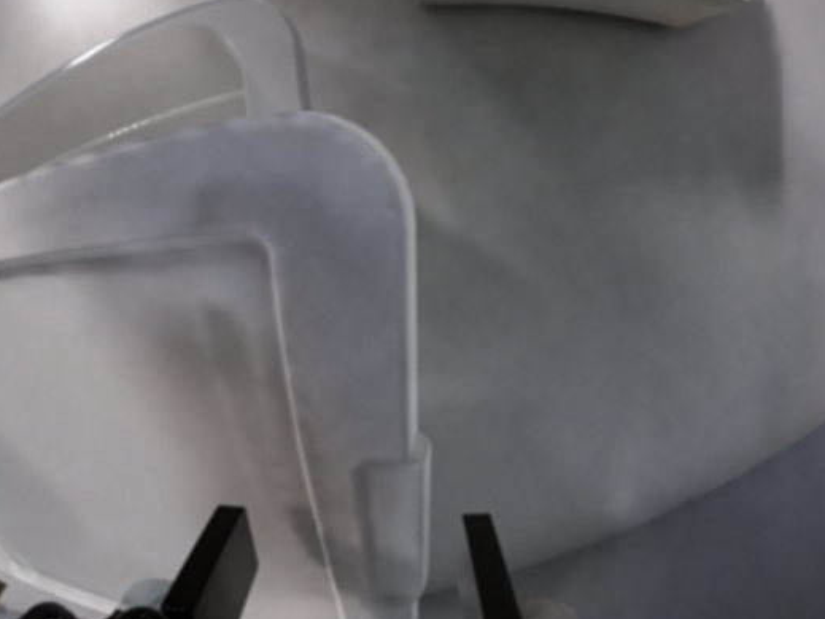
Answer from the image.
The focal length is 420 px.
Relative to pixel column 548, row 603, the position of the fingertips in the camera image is higher.
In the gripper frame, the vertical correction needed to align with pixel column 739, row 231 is 3.6 inches up.
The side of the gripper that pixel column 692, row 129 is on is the right.
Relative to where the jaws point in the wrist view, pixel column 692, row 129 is 5.6 inches up.
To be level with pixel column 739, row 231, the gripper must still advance 4.2 inches.
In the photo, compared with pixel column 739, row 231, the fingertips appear lower.
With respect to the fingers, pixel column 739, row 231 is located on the right.
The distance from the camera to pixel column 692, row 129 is 6.2 inches.
